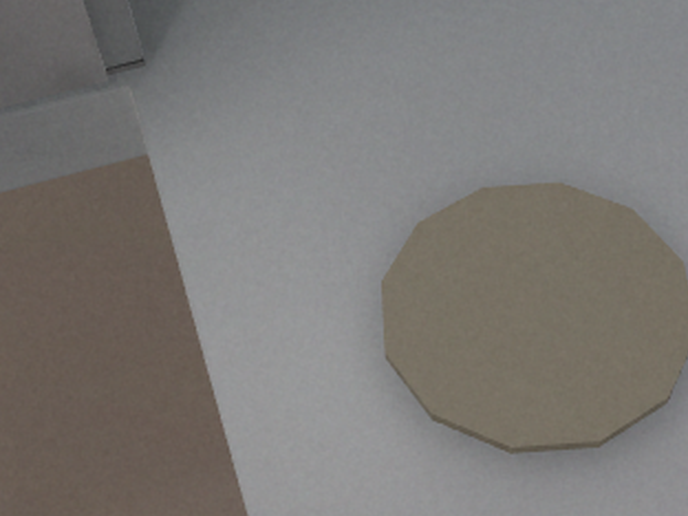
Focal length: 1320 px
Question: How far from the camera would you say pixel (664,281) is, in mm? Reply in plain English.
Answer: Maybe 311 mm.

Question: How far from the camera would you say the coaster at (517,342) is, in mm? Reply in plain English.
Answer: Maybe 305 mm.

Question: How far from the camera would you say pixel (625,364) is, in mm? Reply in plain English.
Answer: Maybe 299 mm.

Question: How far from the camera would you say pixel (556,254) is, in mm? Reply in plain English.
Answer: Maybe 318 mm.

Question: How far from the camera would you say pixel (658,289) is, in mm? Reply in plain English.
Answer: Maybe 310 mm.

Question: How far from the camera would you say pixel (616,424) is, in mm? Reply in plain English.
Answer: Maybe 290 mm.

